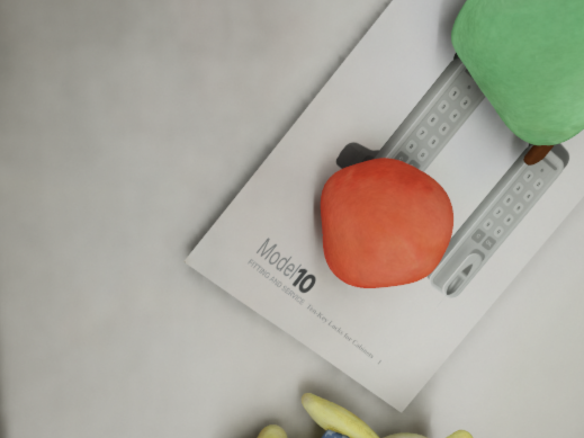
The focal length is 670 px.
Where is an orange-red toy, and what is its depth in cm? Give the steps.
Pixel: (384, 211)
Opposite edges: (321, 226), (453, 218)
Span in pixels = √((453 - 321)² + (226 - 218)²) = 132 px
Real span ≈ 5.2 cm
Depth = focal length · real span / span in pixels = 670 · 5.2 / 132 = 26.4 cm
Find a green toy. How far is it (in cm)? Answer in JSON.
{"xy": [580, 26], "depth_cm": 24.0}
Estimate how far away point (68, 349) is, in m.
0.29
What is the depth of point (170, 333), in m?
0.30
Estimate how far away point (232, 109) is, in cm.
27.5
